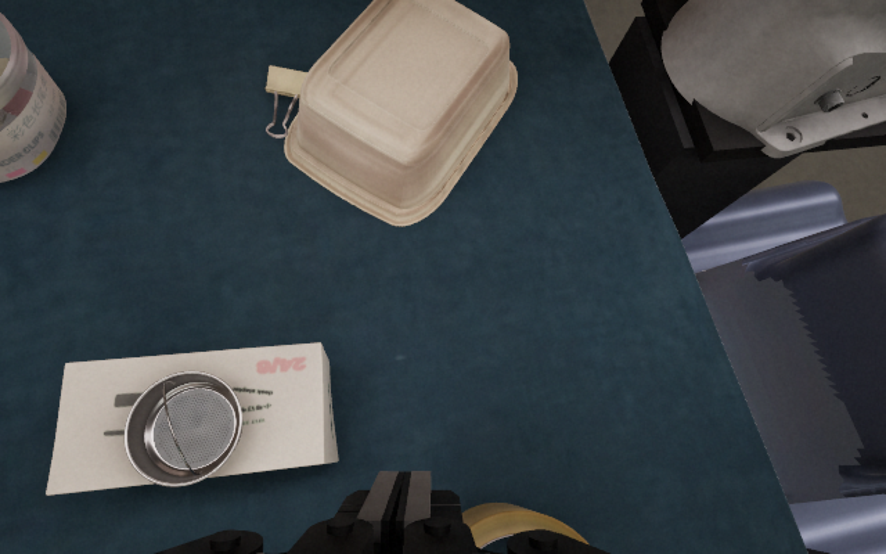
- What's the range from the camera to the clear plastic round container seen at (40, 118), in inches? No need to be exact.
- 13 in.
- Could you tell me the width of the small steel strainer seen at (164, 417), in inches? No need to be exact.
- 2 in.
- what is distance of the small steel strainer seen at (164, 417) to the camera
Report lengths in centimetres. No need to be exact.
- 24 cm.
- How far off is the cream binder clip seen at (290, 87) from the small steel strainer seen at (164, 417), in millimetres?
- 252 mm.
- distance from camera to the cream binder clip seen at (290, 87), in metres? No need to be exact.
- 0.38 m.
